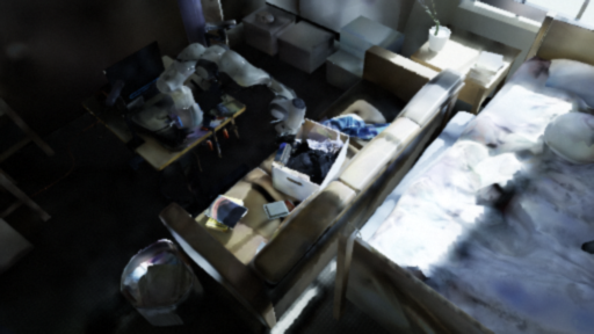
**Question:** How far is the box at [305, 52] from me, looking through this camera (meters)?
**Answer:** 3.71

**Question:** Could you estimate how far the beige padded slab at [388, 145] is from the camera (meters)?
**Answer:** 2.09

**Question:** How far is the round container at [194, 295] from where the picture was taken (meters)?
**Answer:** 2.27

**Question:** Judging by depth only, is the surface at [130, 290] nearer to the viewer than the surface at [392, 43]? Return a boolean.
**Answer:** true

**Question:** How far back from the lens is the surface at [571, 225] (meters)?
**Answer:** 1.88

